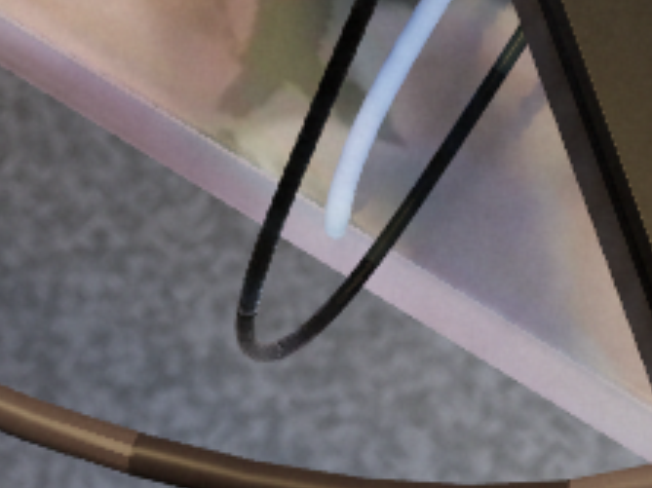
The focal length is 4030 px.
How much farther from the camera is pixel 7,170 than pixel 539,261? Approx. 0.742 m
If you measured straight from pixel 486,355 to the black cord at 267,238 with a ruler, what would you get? Approx. 0.155 m
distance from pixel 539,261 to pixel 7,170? Approx. 0.760 m
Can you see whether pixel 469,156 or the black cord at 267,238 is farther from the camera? Pixel 469,156
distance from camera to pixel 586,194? Approx. 0.428 m
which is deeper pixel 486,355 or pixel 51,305 Pixel 51,305
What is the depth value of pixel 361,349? Approx. 1.476 m
